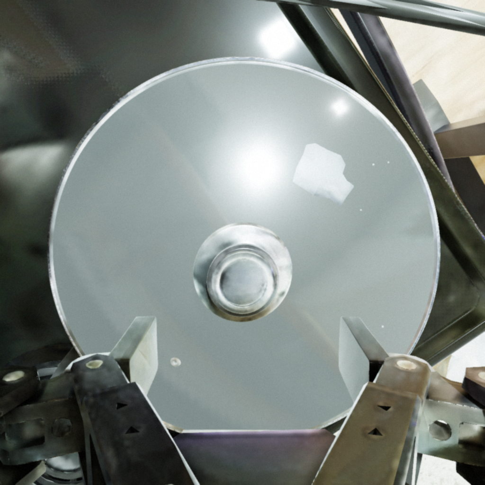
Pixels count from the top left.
you're the gripper. is the surface at (334, 18) less than 5 inches from your fingertips?
No.

What lateral offset do the fingertips have to make up to be aligned with the surface at (263, 24)?
Right 0.6 inches.

Distance from the jaw tips to the surface at (263, 24) along the approach axis?
Approximately 7.6 inches.

Give me the fingertip distance to the surface at (273, 46).
Approximately 10.0 inches.

